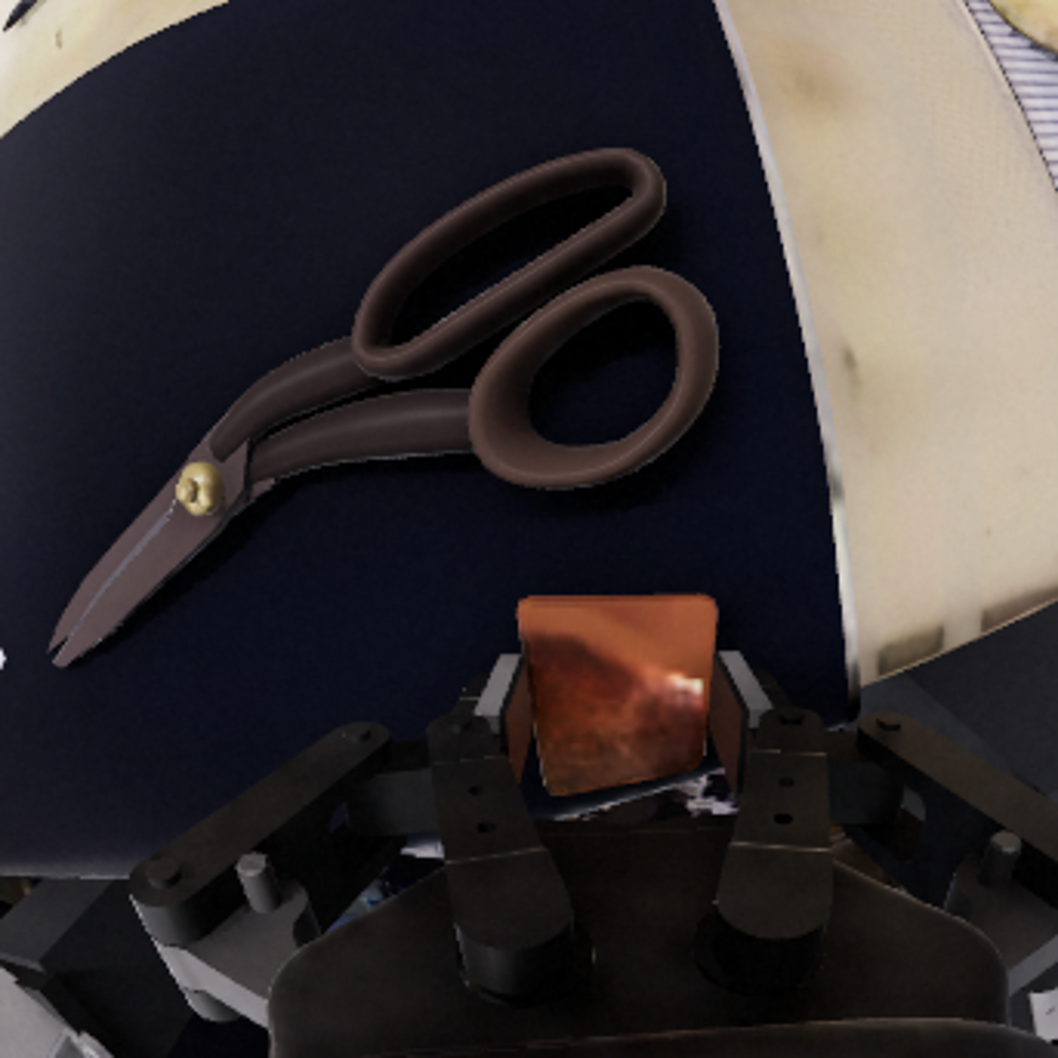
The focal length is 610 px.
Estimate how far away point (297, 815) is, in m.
0.074
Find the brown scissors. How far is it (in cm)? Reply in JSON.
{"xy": [177, 529], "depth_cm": 15.0}
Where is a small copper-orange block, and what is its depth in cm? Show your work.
Pixel: (649, 661)
Edge pixels: (531, 695), (709, 695)
Apparent size = 709 − 531 = 178 px
True size ≈ 4.5 cm
Depth = focal length × true size ÷ apparent size = 610 × 4.5 ÷ 178 = 15.4 cm
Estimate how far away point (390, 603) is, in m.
0.167
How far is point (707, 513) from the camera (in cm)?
16.6
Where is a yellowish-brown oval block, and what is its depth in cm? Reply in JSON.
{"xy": [1044, 13], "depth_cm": 13.5}
